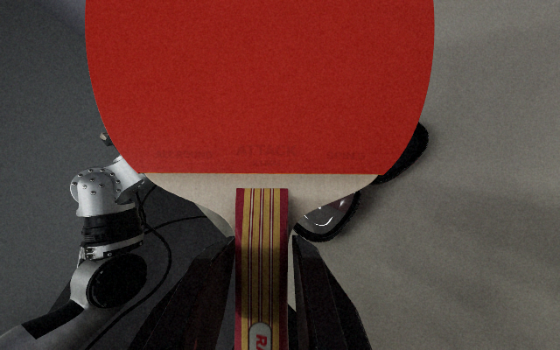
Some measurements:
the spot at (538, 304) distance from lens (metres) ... 0.13
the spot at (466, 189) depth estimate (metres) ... 0.18
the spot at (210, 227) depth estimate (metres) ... 1.62
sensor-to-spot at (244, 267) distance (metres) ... 0.07
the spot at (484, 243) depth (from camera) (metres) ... 0.16
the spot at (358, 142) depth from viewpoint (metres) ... 0.08
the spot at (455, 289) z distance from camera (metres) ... 0.16
